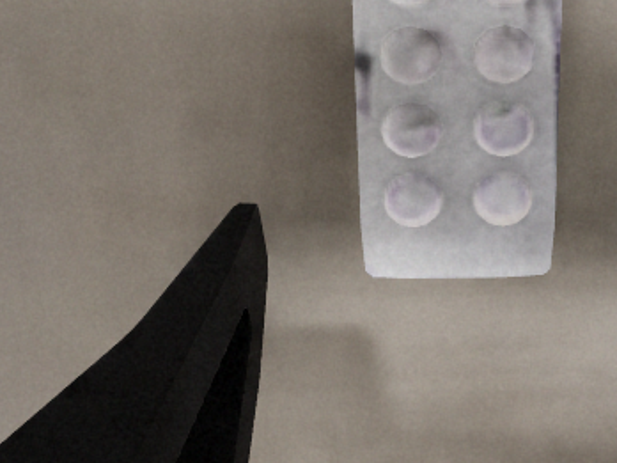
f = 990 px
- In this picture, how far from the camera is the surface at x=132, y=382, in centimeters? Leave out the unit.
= 10.5
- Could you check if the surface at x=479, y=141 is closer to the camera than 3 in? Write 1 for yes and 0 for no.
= 0
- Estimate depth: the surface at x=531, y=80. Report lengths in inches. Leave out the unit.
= 6.5
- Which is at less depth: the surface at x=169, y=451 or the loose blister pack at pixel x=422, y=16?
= surface at x=169, y=451
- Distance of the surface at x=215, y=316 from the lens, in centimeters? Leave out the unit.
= 12.0
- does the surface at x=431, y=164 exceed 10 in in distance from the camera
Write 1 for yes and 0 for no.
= 0
